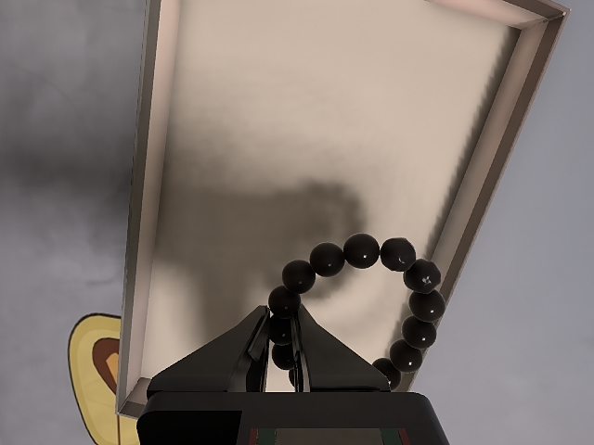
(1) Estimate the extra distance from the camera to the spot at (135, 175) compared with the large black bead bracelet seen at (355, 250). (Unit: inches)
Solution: The spot at (135, 175) is 1.5 inches farther back.
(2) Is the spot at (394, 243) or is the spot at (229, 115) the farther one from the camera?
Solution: The spot at (229, 115) is the farther one.
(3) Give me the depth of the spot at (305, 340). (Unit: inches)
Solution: 4.2 inches or so.
